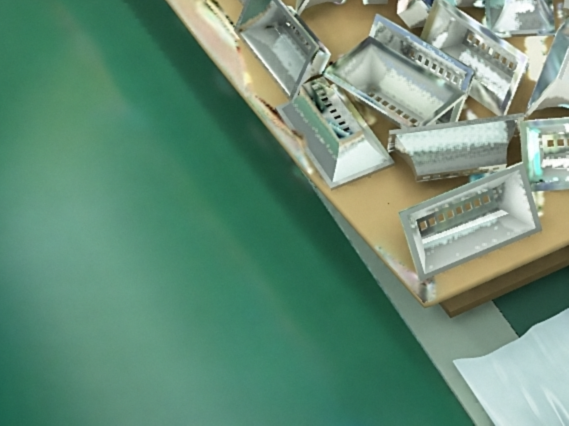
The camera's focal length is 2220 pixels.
**Question:** The silvery rectangular tray located at (515, 194) — real length in mm? Just the number.
**Answer:** 63

**Question:** depth of the silvery rectangular tray located at (515, 194)
(Unit: mm) Just the number.
**Answer:** 1015

